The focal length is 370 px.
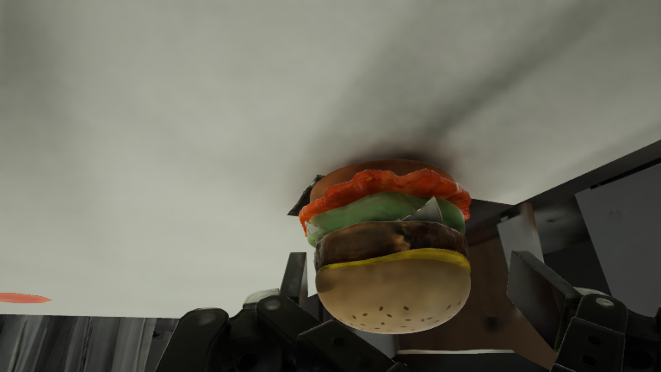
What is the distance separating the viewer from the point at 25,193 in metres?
0.174

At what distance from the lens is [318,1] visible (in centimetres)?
8.6

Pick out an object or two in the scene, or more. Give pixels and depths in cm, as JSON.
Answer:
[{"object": "toy hamburger", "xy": [381, 287], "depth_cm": 12.9}]

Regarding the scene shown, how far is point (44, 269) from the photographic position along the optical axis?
30.2 cm

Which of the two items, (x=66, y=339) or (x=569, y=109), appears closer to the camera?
(x=569, y=109)

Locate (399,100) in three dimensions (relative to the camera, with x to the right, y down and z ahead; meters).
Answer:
(0.022, -0.027, 0.119)

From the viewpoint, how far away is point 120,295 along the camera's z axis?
416mm

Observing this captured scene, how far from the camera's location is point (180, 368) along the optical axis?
0.086 meters

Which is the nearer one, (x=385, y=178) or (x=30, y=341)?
(x=385, y=178)

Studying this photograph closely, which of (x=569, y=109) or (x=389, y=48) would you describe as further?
(x=569, y=109)

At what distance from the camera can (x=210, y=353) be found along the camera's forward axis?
9.3cm

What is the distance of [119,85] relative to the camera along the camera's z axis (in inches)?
4.32

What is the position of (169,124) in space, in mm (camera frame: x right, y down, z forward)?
(-56, -21, 128)

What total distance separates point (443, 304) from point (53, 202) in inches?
7.42

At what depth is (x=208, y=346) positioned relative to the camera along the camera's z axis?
0.093 metres

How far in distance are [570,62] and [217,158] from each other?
0.124m

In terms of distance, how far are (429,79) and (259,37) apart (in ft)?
0.166

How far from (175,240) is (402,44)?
0.202 meters
